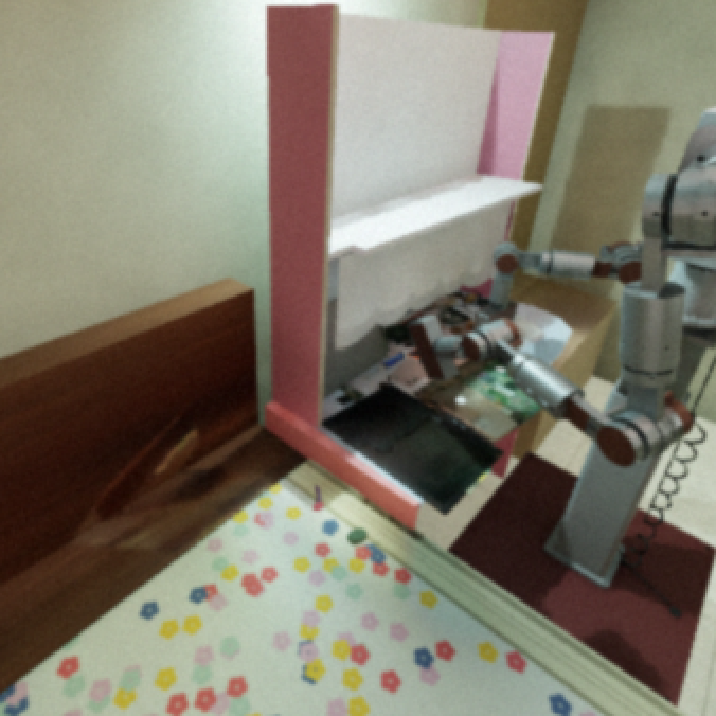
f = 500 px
Operator: what depth is the black laptop screen at
A rough figure will do. Answer in a sentence.
Robot: The depth is 119 cm.
Operator: how long is the black laptop screen actually, not in the image
A rough figure will do. Tell me briefly.
Robot: About 36 cm.
